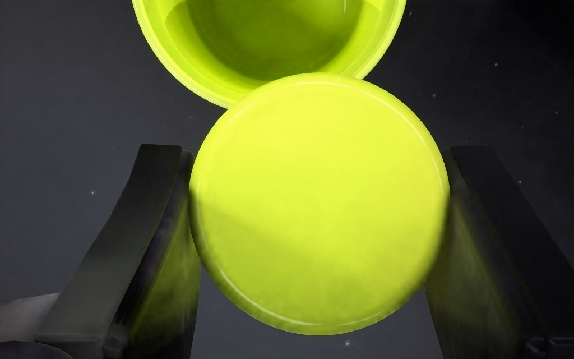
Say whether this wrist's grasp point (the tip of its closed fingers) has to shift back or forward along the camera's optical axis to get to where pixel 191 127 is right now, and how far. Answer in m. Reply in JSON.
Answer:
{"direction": "forward", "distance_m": 0.218}

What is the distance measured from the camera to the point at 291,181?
0.247ft

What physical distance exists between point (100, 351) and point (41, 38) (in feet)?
0.91

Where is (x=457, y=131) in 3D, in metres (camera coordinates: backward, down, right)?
(-0.308, -0.022, 0.079)

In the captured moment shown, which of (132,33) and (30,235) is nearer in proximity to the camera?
(132,33)

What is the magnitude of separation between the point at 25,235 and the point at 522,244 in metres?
0.30

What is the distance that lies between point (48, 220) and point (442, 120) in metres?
0.19

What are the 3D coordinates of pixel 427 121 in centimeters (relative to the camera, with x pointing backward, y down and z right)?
(-30.7, -2.7, 6.5)

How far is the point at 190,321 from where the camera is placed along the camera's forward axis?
0.259 feet

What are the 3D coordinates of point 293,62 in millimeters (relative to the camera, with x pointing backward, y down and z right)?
(-293, -51, 3)

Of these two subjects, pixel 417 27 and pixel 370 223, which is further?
pixel 417 27

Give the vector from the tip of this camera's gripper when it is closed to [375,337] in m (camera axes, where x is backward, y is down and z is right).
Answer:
(-0.240, 0.073, 0.040)

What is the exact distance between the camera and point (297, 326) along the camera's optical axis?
0.07m

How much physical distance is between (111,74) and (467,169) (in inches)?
9.89

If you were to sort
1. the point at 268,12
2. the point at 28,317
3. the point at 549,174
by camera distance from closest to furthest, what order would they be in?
the point at 28,317, the point at 268,12, the point at 549,174

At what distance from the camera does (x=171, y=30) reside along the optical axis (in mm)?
225

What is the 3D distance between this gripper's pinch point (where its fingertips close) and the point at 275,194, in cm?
1.6

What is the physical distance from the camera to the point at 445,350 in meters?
0.08

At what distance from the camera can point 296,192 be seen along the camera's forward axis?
75 mm

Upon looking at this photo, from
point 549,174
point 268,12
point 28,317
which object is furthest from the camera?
point 549,174

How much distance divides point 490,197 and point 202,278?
0.865ft

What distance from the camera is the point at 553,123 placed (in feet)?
1.01

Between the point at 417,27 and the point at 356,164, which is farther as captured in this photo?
the point at 417,27

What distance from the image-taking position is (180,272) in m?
0.07

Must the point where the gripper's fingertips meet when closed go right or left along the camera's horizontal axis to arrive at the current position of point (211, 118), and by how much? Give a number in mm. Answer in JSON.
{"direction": "left", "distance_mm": 38}

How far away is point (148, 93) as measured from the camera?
0.30 m

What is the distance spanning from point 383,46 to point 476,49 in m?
0.11
